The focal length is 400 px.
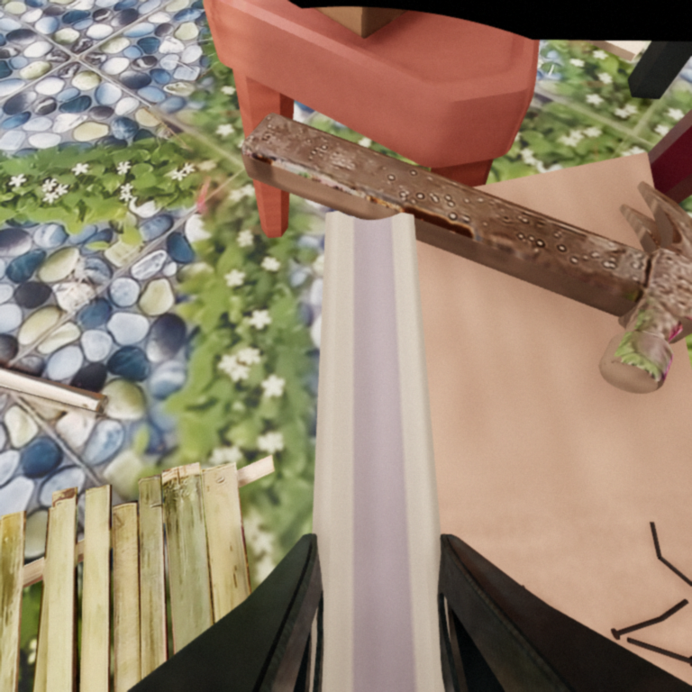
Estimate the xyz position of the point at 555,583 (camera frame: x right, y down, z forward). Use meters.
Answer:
(0.091, 0.103, 0.176)

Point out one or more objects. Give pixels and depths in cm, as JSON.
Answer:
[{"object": "green bamboo slat panel", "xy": [144, 576], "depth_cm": 35.3}, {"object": "rusty brown hammer", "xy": [488, 240], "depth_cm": 22.1}]

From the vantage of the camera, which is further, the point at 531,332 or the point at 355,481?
the point at 531,332

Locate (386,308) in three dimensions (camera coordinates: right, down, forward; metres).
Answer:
(0.013, -0.011, 0.124)

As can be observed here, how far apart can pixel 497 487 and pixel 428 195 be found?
0.160 meters

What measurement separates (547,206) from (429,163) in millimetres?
83

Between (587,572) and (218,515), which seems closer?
(587,572)

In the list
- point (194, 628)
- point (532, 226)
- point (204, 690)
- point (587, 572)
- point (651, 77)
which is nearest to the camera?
point (204, 690)

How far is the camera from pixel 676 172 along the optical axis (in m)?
0.301

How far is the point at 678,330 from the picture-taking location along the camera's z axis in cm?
20.0

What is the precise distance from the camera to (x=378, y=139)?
0.288m

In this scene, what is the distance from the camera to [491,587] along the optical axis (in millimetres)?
67

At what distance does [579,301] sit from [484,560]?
191 mm

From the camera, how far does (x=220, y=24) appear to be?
298 millimetres

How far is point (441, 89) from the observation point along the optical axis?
240 millimetres

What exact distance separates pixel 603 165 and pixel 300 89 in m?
0.220

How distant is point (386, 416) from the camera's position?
0.358ft

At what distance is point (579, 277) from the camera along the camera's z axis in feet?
0.696
